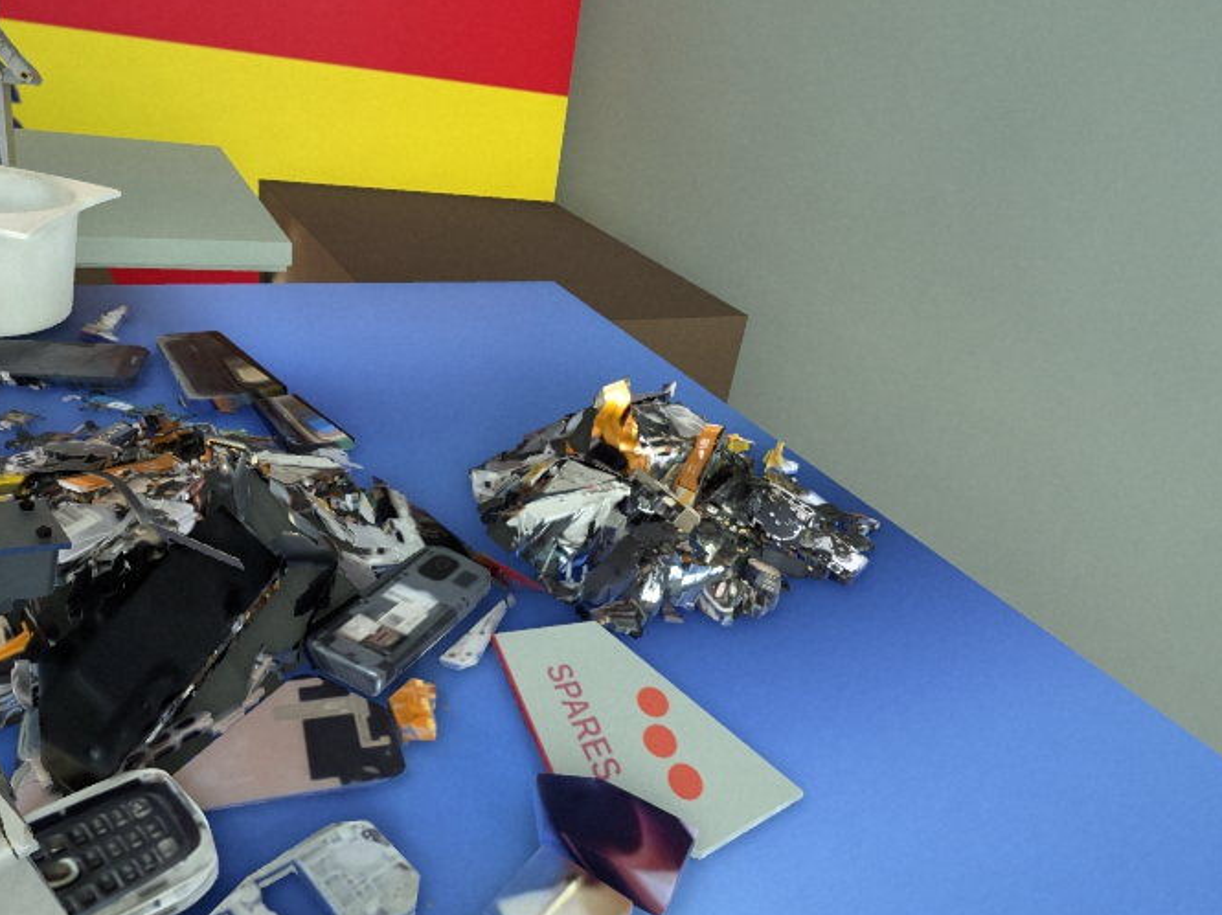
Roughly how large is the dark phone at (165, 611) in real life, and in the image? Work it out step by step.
True span ≈ 13.9 cm
Endpoints: (40, 757), (241, 523)
Span in pixels = √((241 − 40)² + (757 − 523)²) = 308 px
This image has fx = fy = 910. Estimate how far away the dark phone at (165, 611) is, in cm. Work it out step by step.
Depth = focal length × true span ÷ span in pixels = 910 × 13.9 ÷ 308 = 41.1 cm
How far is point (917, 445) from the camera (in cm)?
114.0
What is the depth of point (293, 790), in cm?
39.6
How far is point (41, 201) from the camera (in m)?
0.776
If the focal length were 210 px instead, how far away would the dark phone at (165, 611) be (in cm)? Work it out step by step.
Depth = focal length × true span ÷ span in pixels = 210 × 13.9 ÷ 308 = 9.5 cm
